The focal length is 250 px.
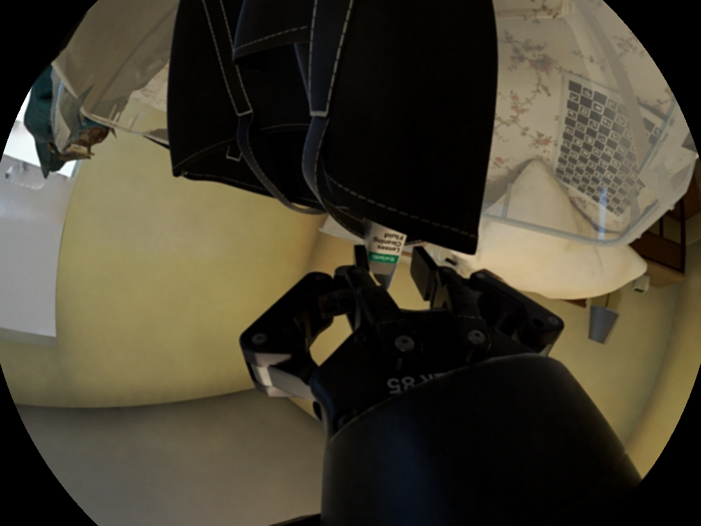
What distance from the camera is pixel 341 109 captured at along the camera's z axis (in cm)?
10.0

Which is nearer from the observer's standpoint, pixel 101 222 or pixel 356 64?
pixel 356 64

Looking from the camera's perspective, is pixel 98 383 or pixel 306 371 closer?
pixel 306 371

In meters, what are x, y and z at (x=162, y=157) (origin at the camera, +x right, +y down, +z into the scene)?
(-0.973, -0.544, 0.965)

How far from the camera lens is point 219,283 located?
4.926 feet

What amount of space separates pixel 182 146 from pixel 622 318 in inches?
84.76

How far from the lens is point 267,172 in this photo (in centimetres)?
33.0

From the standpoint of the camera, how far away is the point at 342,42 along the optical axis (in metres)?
0.09

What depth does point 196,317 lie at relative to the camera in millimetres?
1405

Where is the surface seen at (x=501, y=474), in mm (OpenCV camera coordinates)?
(19, 27, 20)

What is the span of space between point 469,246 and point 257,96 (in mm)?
286

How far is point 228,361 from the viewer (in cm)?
170.4

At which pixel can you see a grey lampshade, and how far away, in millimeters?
(602, 328), 860 millimeters

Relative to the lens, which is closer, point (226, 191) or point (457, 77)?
point (457, 77)

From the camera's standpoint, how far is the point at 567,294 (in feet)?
1.97

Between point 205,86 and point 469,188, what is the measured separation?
32.7 centimetres

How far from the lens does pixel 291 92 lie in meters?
0.22

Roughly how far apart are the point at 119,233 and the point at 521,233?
63.28 inches
